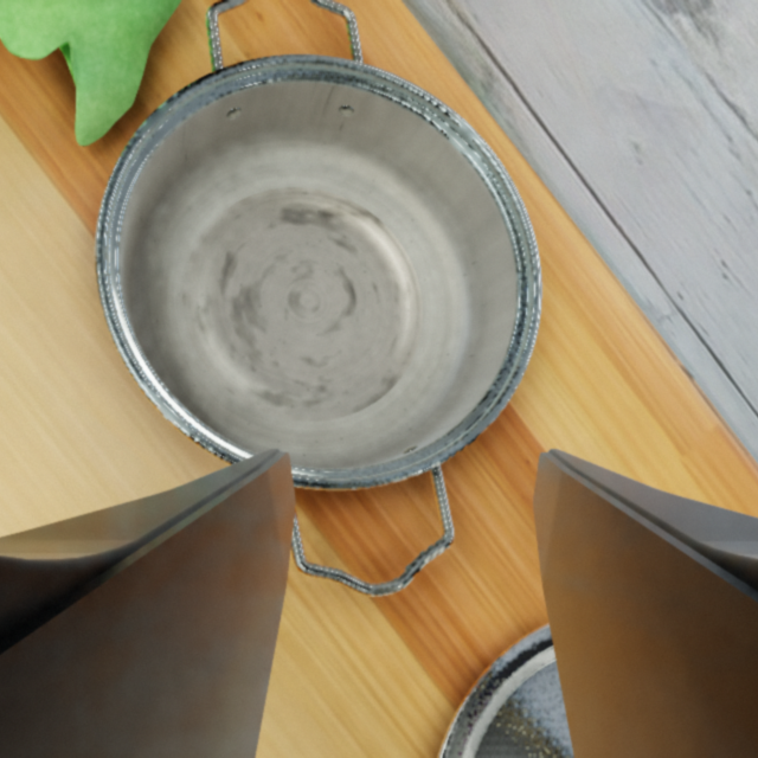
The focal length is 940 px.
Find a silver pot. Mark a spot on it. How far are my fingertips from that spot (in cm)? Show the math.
Where the fingertips would meet: at (414, 474), depth ≈ 13.1 cm
Silver pot: at (255, 243), depth ≈ 23.0 cm
Forward = object depth - fingertip depth = 23.0 - 13.1 = 9.9 cm
Right of the fingertips ≈ -3.9 cm
Down from the fingertips ≈ -4.7 cm
Straight-line distance = √(forward² + right² + down²) = √(9.9² + (-3.9)² + (-4.7)²) = 11.6 cm
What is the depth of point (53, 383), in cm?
21.1
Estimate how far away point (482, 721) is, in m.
0.22
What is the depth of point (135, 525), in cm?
7.4
